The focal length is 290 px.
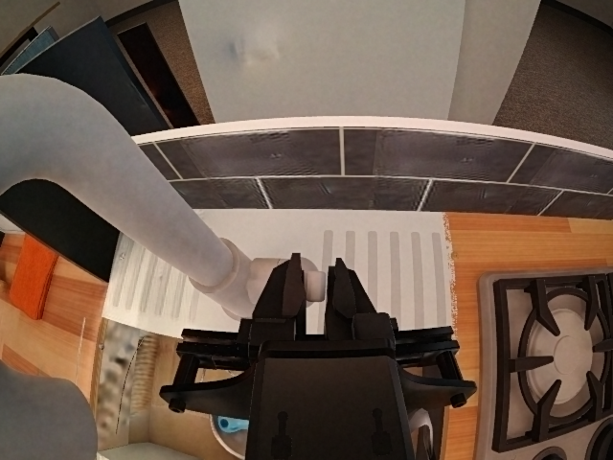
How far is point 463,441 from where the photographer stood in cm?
15.2

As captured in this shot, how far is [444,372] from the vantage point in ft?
0.262

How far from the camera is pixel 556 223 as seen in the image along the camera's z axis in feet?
0.694

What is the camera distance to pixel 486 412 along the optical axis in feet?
0.497

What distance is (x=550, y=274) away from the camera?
18.2 cm

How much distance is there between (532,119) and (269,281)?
138.9 cm

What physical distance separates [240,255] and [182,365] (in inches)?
3.40

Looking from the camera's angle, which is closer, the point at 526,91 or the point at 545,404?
the point at 545,404

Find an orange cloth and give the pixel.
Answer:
(30, 263)

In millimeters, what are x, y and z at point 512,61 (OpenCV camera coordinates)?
(589, -480, 580)

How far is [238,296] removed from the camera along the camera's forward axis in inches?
6.64

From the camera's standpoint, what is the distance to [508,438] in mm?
136

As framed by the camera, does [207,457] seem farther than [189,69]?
No

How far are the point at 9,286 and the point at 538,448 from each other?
25.31 inches

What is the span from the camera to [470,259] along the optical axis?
0.212 meters

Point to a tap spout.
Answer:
(104, 168)

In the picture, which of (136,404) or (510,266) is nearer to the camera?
(510,266)

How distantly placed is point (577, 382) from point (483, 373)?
0.093m

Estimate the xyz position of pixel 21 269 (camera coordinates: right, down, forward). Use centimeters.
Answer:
(-39.6, 5.5, 26.1)
